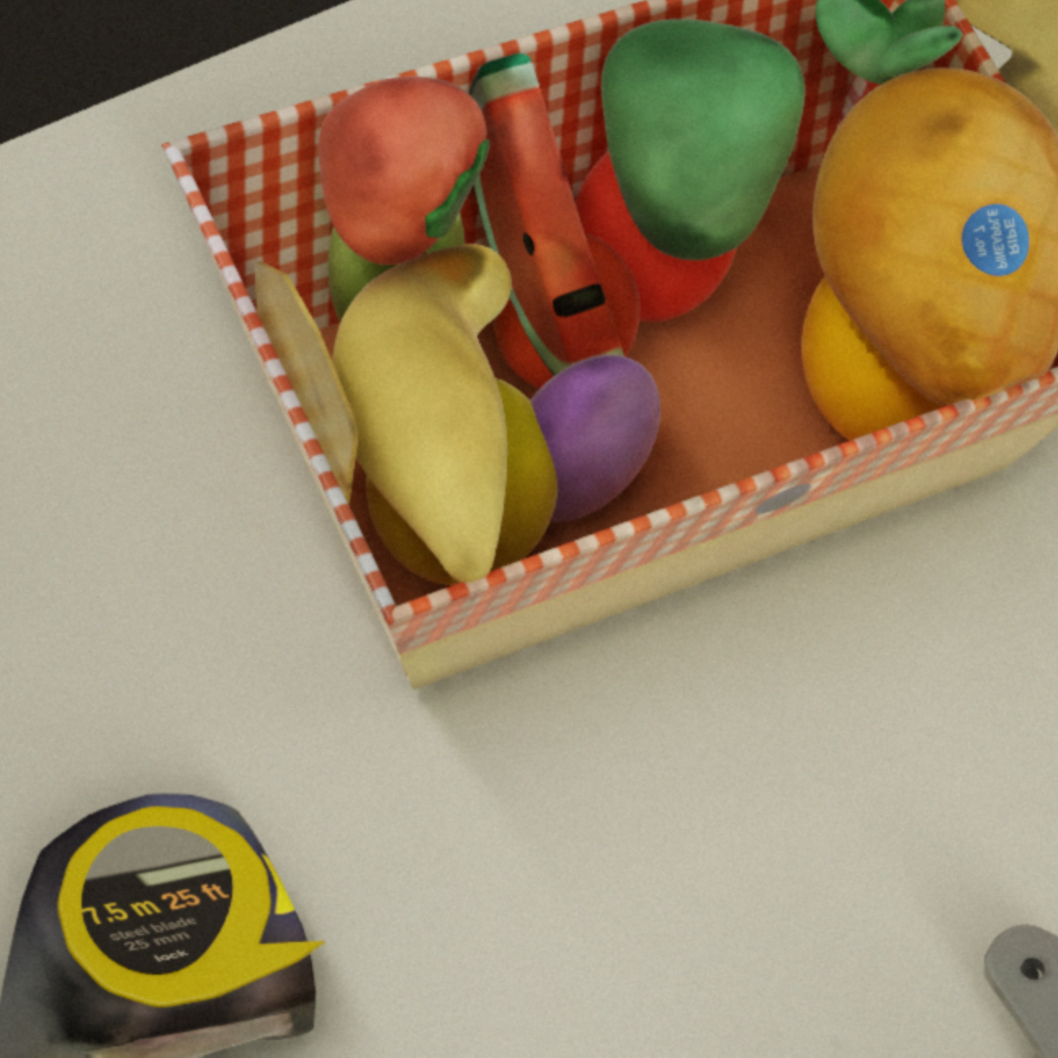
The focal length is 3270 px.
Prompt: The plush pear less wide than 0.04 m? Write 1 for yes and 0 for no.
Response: 0

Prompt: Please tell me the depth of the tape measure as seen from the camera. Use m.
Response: 0.912

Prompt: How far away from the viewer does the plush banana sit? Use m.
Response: 0.956

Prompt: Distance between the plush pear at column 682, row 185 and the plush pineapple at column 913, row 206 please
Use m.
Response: 0.075

